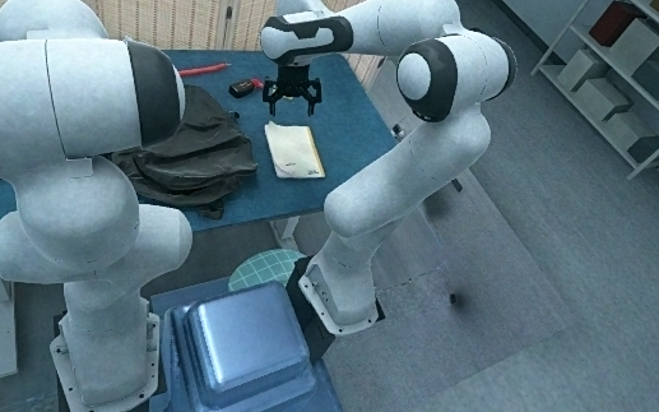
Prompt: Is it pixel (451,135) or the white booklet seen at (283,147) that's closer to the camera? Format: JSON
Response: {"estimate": "pixel (451,135)"}

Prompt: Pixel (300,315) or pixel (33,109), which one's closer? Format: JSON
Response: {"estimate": "pixel (33,109)"}

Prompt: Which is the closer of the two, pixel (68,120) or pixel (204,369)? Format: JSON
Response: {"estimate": "pixel (68,120)"}

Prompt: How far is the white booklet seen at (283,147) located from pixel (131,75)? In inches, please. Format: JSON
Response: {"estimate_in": 38.5}

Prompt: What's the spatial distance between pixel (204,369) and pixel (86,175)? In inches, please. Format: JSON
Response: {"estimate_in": 24.5}

